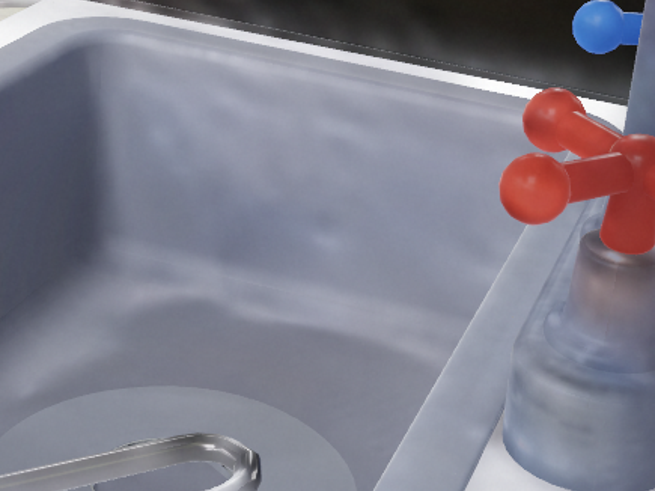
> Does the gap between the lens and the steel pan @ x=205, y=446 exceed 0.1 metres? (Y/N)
Y.
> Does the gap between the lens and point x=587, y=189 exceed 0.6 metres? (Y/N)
N.
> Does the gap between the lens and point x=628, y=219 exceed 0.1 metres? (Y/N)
Y.
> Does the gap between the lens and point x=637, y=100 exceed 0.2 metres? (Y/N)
Y.
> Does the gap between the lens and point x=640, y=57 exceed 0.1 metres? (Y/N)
Y.
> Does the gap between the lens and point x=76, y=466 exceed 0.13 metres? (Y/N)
Y.
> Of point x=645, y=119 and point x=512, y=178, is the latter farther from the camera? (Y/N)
N.
